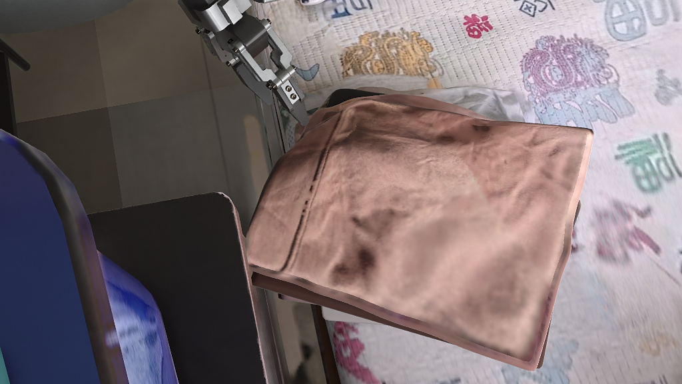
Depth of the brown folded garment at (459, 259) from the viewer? around 64.1 cm
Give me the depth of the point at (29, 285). around 21.0 cm
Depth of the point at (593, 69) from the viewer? around 92.5 cm
